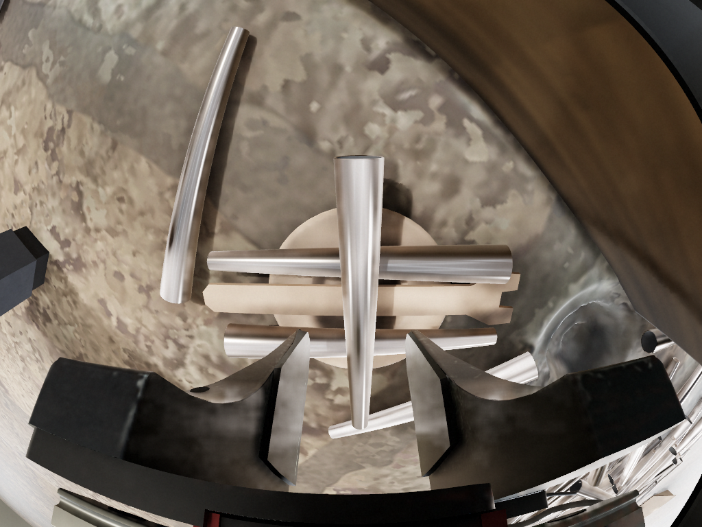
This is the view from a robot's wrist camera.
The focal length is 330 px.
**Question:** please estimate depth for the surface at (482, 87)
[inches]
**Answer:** 5.3 inches, roughly.

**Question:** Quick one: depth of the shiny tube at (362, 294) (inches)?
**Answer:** 5.7 inches from the camera.

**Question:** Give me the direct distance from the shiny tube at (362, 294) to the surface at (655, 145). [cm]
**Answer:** About 12.7 centimeters, straight-line.

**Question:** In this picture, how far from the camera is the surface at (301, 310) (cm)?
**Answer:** It's roughly 18.0 centimeters from the lens.

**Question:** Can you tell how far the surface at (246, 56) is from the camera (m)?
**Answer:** I'd say 0.143 meters.

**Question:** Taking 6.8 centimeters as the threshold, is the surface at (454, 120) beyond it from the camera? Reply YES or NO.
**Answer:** YES

